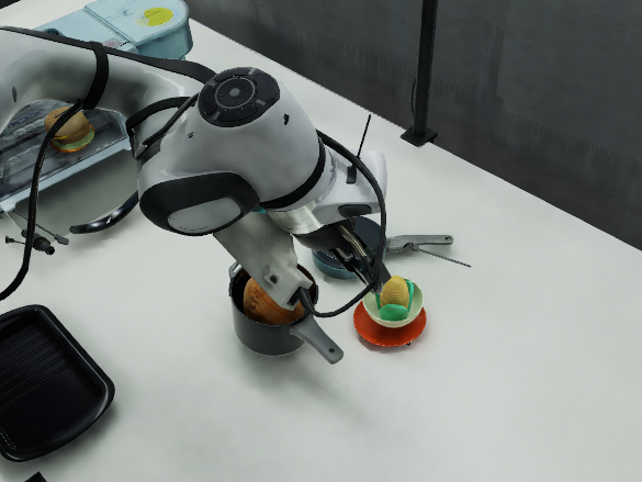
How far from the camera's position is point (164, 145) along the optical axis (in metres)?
0.69

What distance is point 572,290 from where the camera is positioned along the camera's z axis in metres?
1.06

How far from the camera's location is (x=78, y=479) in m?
0.91

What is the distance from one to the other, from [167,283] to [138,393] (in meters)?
0.19

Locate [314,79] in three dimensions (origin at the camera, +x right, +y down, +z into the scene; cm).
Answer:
(-1.9, -45.5, 213.9)

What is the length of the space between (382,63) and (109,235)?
3.330ft

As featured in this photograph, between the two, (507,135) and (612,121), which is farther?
(507,135)

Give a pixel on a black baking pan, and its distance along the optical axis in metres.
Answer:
(25,417), 0.974 metres

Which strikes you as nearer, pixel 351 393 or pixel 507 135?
pixel 351 393

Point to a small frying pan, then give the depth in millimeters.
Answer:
(397, 246), 1114 millimeters

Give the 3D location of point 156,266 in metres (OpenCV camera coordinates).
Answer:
(-0.252, 0.039, 1.156)

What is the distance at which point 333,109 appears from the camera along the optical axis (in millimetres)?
1413

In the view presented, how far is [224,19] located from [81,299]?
4.522 ft

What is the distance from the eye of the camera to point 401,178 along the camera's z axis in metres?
1.26

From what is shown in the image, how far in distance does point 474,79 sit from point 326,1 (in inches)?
17.31

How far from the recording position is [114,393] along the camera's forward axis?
0.96 meters

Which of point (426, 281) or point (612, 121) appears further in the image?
point (612, 121)

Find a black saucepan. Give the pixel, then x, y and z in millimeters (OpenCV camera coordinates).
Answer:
(281, 338), at (-51, 126, 973)

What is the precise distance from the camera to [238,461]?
91.1cm

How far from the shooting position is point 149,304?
1.10 m
